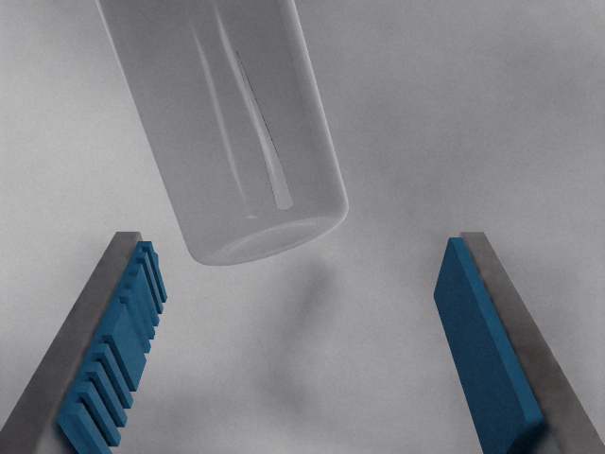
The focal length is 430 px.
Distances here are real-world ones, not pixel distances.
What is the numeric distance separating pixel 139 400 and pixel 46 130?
14.6cm

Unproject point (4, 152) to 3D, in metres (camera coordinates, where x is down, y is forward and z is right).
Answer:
(-0.036, 0.210, -0.145)

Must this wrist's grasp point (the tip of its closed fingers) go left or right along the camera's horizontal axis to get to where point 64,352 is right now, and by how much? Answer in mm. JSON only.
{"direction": "left", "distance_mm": 43}

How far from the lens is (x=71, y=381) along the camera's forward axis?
0.07m

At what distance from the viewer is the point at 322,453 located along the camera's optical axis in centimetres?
22.1

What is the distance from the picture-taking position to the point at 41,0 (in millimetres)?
189

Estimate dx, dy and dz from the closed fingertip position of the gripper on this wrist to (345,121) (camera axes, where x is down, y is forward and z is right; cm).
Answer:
(-5.4, 6.6, 1.8)

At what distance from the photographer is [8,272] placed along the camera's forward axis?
22.7cm

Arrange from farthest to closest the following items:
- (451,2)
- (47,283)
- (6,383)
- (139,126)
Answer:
(6,383)
(47,283)
(139,126)
(451,2)

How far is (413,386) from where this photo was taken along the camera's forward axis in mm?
203

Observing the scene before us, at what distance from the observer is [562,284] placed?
18.0 centimetres

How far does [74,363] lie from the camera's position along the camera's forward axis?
0.252 feet

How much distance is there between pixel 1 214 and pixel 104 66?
0.10 m

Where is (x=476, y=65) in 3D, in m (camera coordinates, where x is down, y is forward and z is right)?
(-0.062, 0.165, 0.067)

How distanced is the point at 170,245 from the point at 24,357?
11.6 centimetres

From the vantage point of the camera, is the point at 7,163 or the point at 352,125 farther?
the point at 7,163

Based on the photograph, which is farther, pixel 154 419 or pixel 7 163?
pixel 154 419

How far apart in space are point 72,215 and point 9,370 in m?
0.11

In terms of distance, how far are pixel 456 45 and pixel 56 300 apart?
22.5 cm

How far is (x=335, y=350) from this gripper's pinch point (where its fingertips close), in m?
0.11

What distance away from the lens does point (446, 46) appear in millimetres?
166

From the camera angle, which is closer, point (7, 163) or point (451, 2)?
point (451, 2)

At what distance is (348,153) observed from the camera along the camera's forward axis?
182mm

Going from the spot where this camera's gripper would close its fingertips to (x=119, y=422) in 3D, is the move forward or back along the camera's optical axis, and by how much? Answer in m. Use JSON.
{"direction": "back", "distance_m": 0.024}

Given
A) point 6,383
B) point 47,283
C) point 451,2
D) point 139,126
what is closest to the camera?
point 451,2

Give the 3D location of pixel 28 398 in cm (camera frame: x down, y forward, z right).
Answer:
(2.8, 7.1, -4.5)

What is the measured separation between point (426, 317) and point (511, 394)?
0.12 meters
